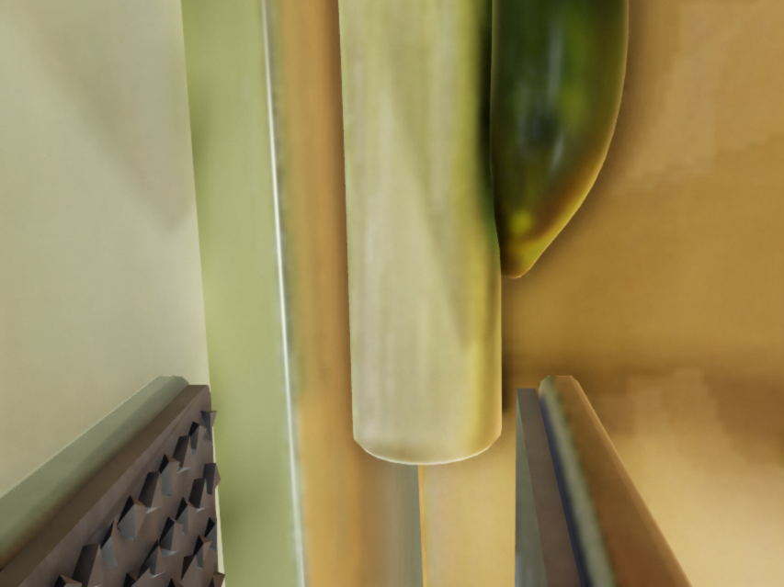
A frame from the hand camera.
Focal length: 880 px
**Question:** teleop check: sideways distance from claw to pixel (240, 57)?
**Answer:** Left by 21 millimeters.

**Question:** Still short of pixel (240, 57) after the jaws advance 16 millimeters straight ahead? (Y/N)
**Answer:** Y.

